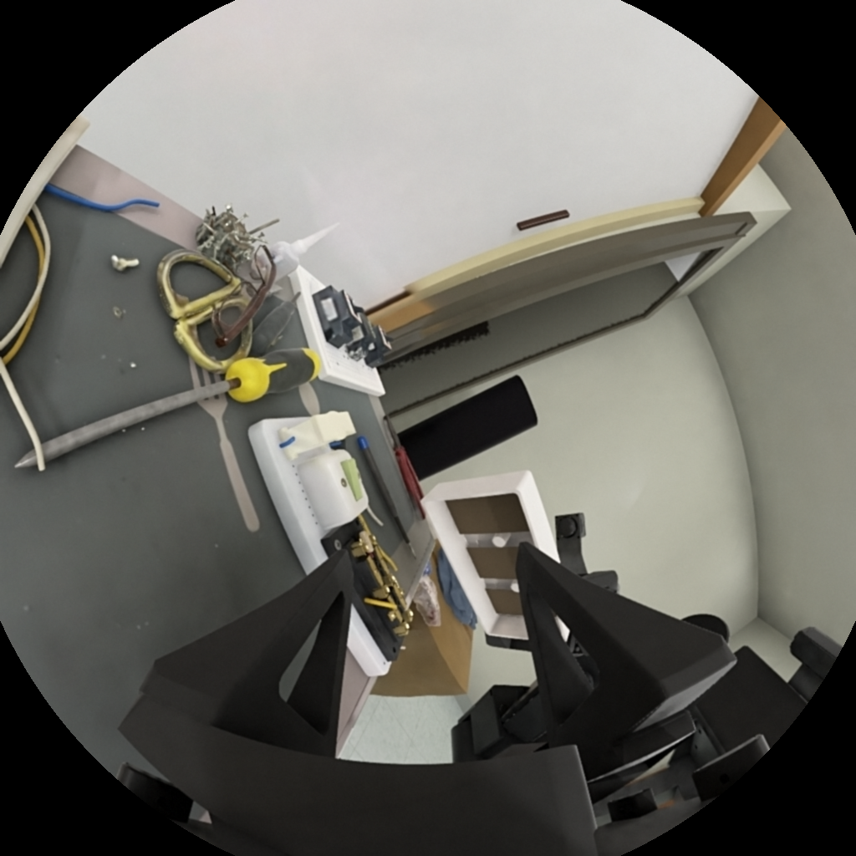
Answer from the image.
Determine whether the brown framed eyeglasses is within 11 inches of the end-effector fingertips. Yes or no?

yes

Give me the in-plane correction for aiming the gripper at the yellow scissors. Round it.

left: 6 inches, up: 3 inches

Advance the TCP 4 inches along its approach direction: would it remain short of the spot at pixel (x=478, y=551)? Yes or no?

no

Lining up with the spot at pixel (x=201, y=299) — what's the left/right and up/down move for the gripper? Round it.

left: 7 inches, up: 4 inches

What lateral offset do the fingertips have to make up to be aligned with the white power strip @ (x=331, y=496)? Round it.

left: 3 inches

